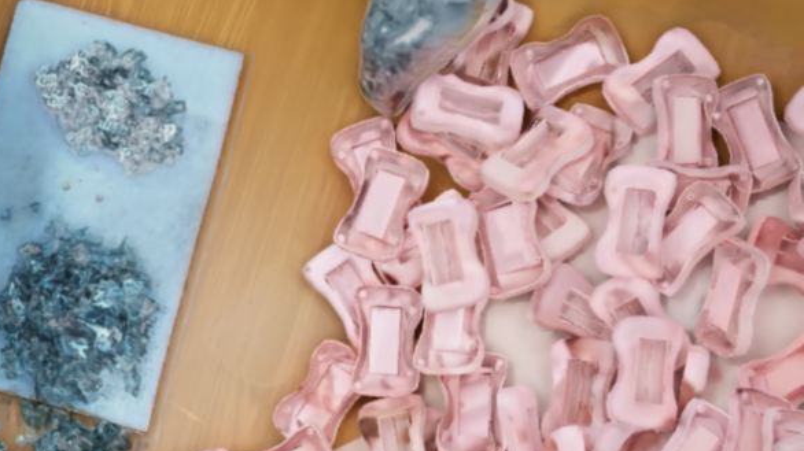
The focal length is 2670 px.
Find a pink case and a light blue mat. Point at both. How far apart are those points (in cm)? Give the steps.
Pink case: at (393, 374), depth ~ 205.4 cm
Light blue mat: at (45, 37), depth ~ 211.7 cm
Difference across the image ~ 38.0 cm
Depth difference = 211.7 - 205.4 = 6.3 cm
Total distance = sqrt(difference across the image**2 + depth difference**2) = sqrt(38.0**2 + 6.3**2) = 38.5 cm
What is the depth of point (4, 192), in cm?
211.0
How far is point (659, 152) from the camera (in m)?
2.04
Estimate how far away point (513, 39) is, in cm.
207.4
